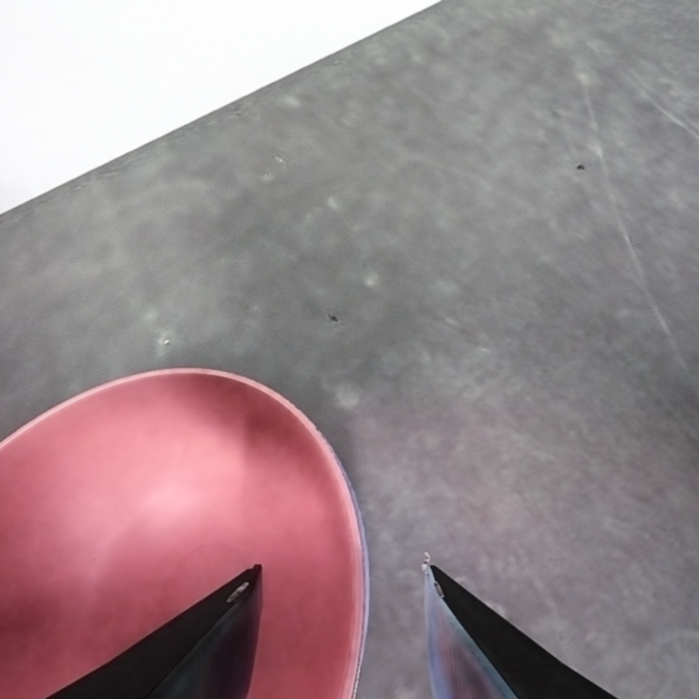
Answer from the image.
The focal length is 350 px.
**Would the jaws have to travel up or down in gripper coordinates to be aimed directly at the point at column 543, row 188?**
It's up in the gripper's frame.

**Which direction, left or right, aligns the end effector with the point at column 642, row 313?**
For the point at column 642, row 313, it's right.

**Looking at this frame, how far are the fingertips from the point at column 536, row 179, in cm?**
29.8 centimetres, roughly.

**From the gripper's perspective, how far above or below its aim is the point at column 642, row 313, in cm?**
Offset is 8.0 centimetres up.

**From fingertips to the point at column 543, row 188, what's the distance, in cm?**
Distance is 29.2 centimetres.

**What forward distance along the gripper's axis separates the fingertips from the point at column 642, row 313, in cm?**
About 13.0 centimetres.

